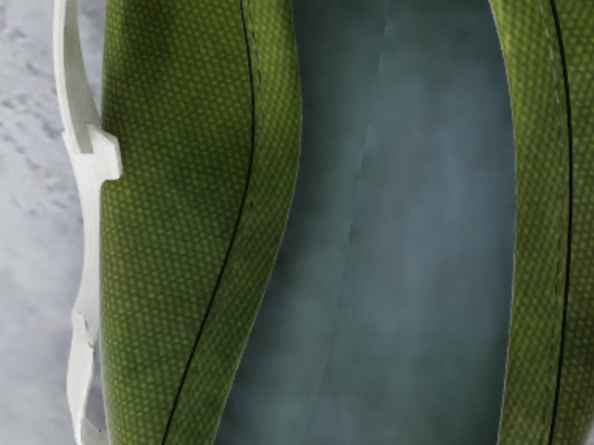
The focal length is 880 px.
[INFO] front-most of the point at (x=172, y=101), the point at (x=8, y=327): The point at (x=172, y=101)
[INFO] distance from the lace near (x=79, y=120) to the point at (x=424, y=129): 5.6 cm
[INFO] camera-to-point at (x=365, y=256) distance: 14.6 cm
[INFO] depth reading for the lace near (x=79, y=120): 11.8 cm
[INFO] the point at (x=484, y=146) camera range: 14.4 cm
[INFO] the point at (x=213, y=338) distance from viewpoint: 12.4 cm
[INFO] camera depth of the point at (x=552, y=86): 10.5 cm
